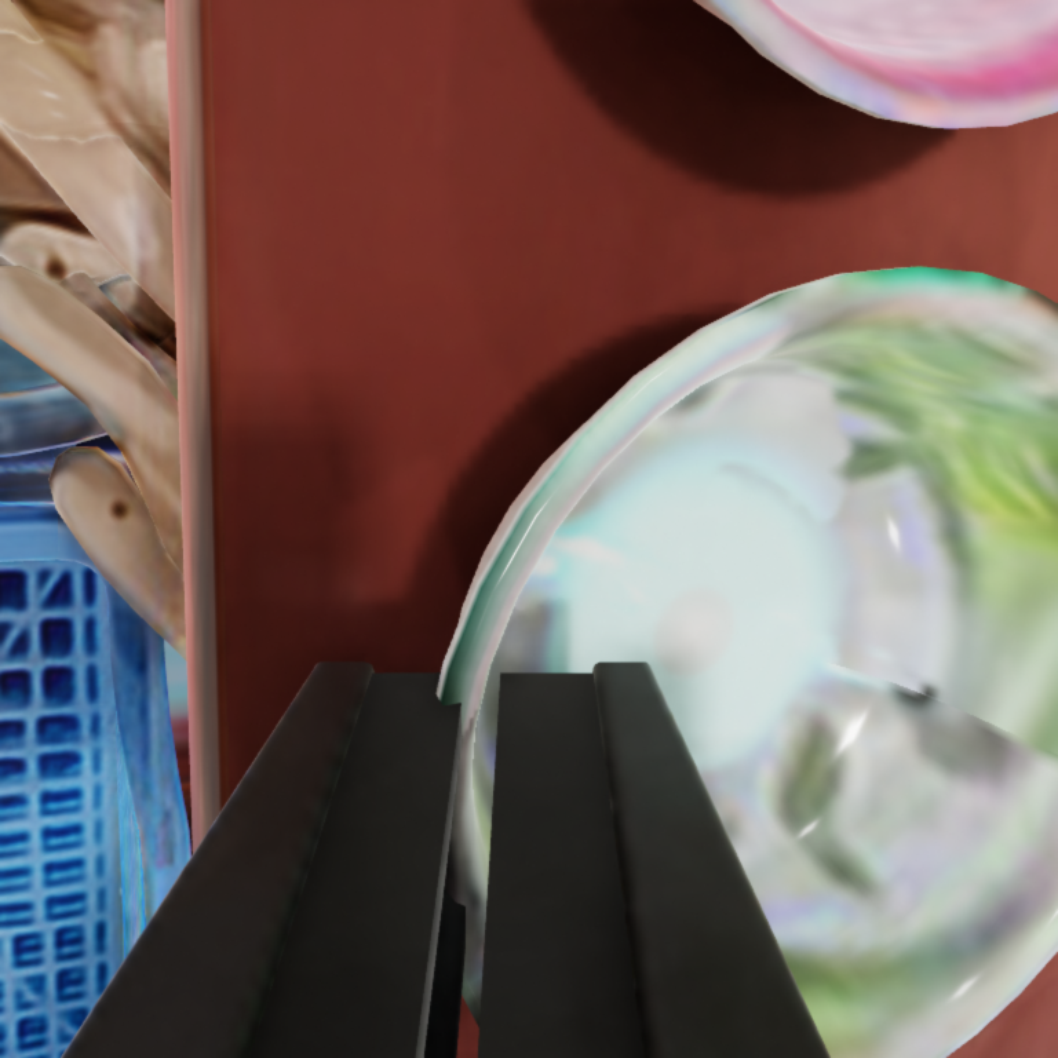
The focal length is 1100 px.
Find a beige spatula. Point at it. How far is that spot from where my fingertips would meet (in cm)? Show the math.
Where the fingertips would meet: pixel (483, 803), depth ≈ 9.0 cm
Beige spatula: pixel (119, 177), depth ≈ 39.4 cm
Forward = object depth − fingertip depth = 39.4 − 9.0 = 30.4 cm
Right of the fingertips ≈ -14.3 cm
Down from the fingertips ≈ -14.9 cm
Total distance = √(forward² + right² + down²) = √(30.4² + (-14.3)² + (-14.9)²) = 36.8 cm
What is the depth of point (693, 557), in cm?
12.6
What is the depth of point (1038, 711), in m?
0.127
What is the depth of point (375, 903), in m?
0.060
